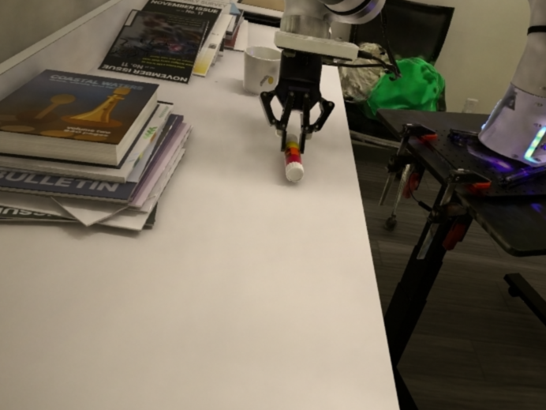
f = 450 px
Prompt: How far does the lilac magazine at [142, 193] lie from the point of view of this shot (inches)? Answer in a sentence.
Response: It's 25.2in away.

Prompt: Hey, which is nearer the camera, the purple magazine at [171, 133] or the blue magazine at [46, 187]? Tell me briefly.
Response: Going with the blue magazine.

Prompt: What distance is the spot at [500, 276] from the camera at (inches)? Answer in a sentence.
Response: It's about 78.6in away.

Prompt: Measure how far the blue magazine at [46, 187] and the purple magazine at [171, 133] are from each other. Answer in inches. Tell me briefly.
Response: Straight line: 9.2in.

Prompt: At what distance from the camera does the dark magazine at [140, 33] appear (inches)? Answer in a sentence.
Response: That's 44.8in.

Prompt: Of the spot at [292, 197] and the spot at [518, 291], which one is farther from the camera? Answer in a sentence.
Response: The spot at [518, 291] is more distant.

